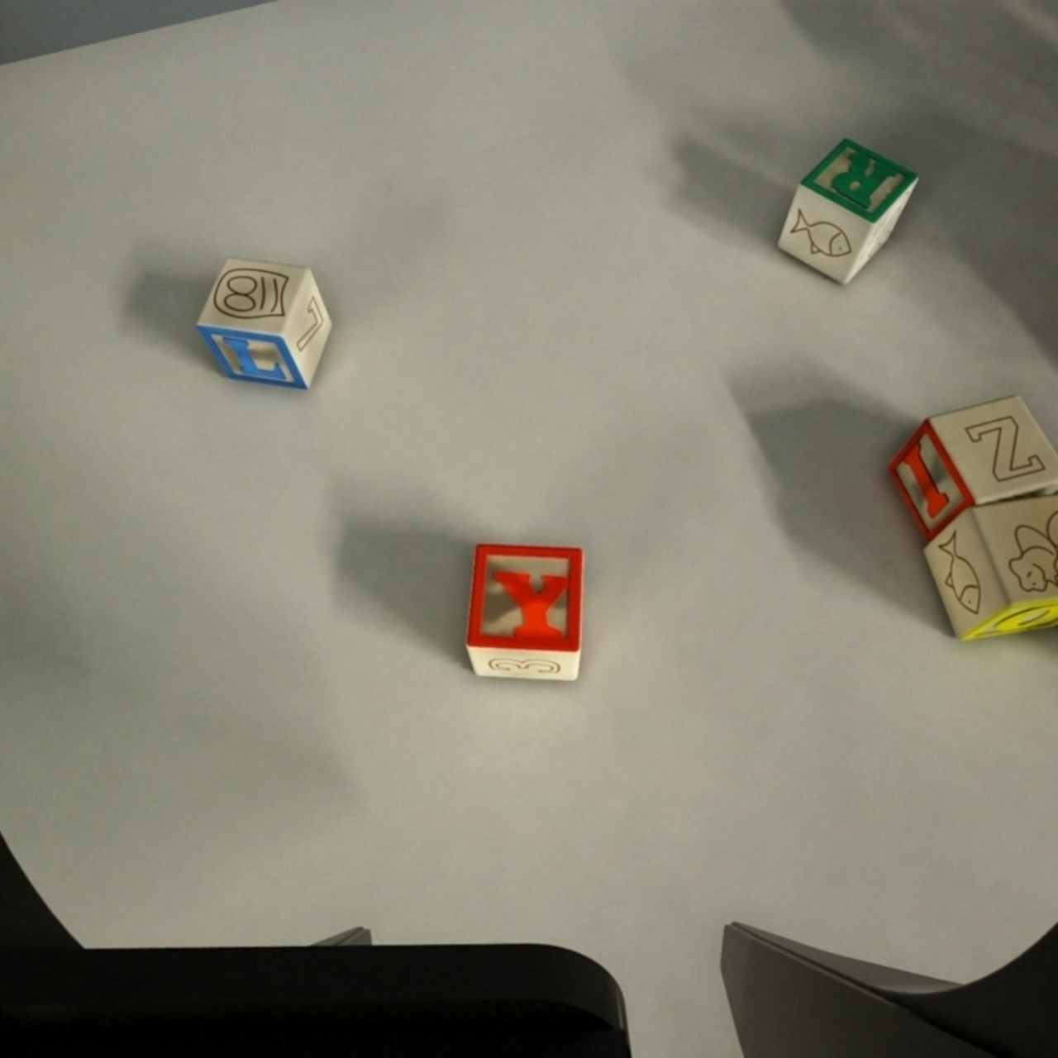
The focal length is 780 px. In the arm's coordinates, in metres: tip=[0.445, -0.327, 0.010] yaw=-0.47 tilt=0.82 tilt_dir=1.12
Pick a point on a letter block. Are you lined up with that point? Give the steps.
Letter block: at (245, 326)
Going straight down, the gripper lands at: (548, 930)
Gap right in the image ≈ -0.094 m
Gap up in the image ≈ 0.173 m
Image right, in the arm's axes = (cos(yaw), sin(yaw)) = (cos(-0.47), sin(-0.47)) = (0.892, -0.453)
Image up, in the arm's axes = (-sin(yaw), cos(yaw)) = (0.453, 0.892)
Move = gap right × image right + gap up × image up = -0.094 × (0.892, -0.453) + 0.173 × (0.453, 0.892) = (-0.005, 0.197) m
Goal = tip + move = (0.445, -0.327) + (-0.005, 0.197) = (0.440, -0.130) m
Length of the move = √((-0.005)² + 0.197²) = 0.197 m
Lined up (within 0.02 m)? 0.197 ≥ 0.02, so no
